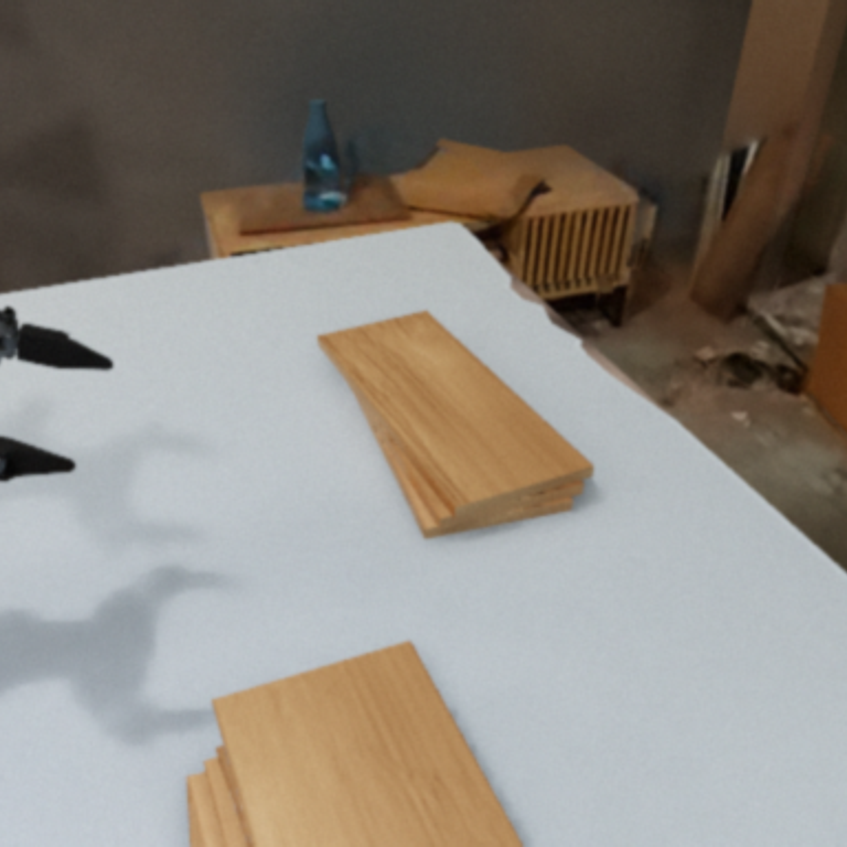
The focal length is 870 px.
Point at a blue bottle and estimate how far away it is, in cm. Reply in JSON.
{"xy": [320, 186], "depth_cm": 234.4}
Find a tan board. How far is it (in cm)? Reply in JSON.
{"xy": [442, 519], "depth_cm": 67.6}
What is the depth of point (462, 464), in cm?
71.1
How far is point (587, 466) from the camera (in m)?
0.699
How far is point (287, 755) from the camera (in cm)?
47.3
